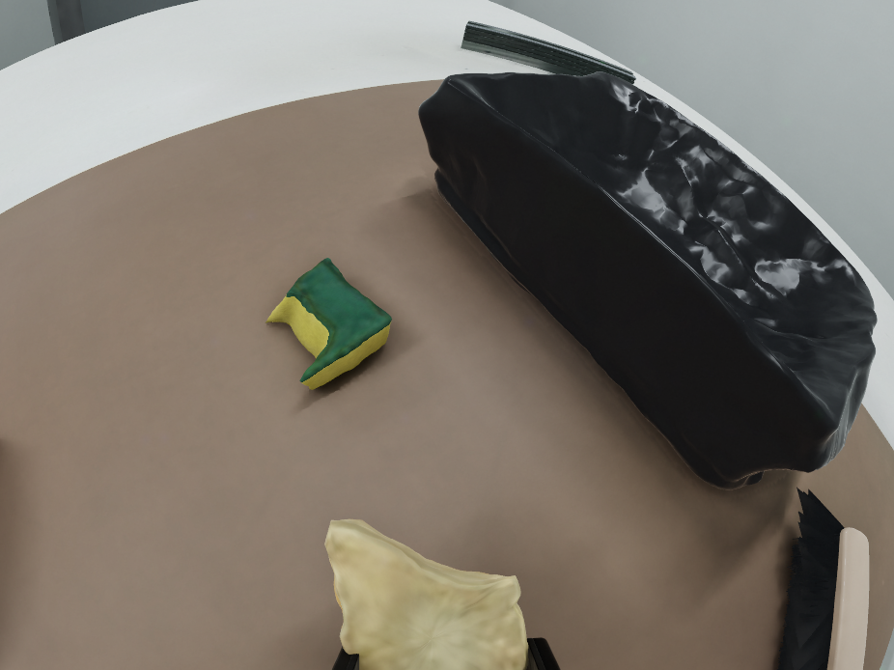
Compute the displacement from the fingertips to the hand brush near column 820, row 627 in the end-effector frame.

right 22.7 centimeters, down 6.1 centimeters and forward 5.4 centimeters

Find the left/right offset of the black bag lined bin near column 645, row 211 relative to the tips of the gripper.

right 17.6 centimeters

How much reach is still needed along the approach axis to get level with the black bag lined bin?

19.8 centimeters

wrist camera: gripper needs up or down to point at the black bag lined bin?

up

